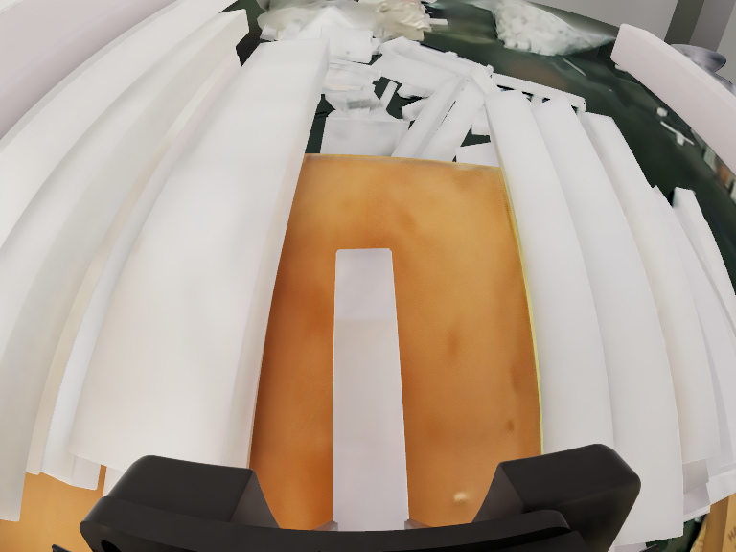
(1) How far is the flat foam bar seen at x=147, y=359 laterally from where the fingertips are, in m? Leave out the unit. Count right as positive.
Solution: -0.111
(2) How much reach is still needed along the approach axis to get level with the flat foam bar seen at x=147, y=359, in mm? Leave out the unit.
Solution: 43
